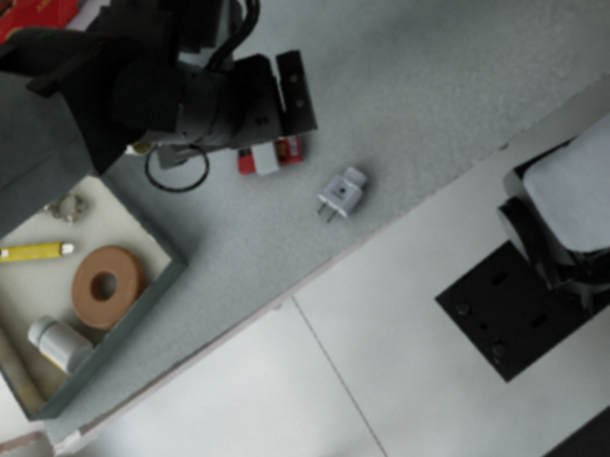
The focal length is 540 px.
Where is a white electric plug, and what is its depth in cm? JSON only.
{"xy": [343, 188], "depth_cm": 52.3}
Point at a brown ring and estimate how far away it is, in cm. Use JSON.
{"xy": [103, 264], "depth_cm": 58.5}
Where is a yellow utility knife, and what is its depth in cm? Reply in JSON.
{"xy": [9, 256], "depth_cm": 64.6}
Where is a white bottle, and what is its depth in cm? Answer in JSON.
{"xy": [65, 350], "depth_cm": 54.5}
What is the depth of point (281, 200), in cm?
55.7
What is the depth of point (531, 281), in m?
0.422
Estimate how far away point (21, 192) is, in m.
0.234
